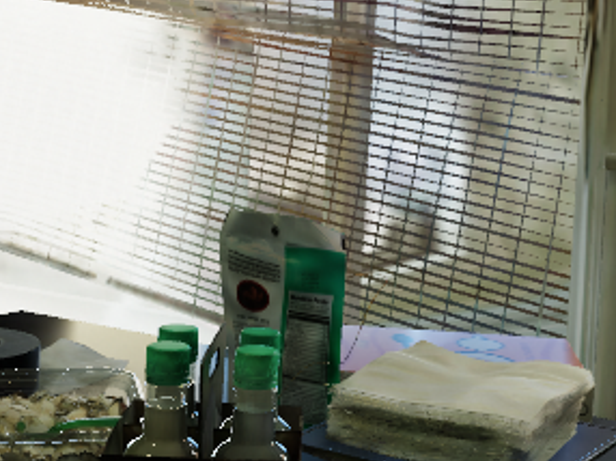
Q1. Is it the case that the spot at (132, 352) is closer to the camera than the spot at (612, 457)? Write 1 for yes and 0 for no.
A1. 0

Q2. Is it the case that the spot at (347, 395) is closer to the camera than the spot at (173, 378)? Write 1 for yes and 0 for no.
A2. 0

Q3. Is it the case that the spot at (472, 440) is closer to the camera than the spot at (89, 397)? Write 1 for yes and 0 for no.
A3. 1

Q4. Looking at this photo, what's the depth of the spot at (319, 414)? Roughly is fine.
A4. 102 centimetres

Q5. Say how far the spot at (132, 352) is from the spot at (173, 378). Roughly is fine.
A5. 72 centimetres

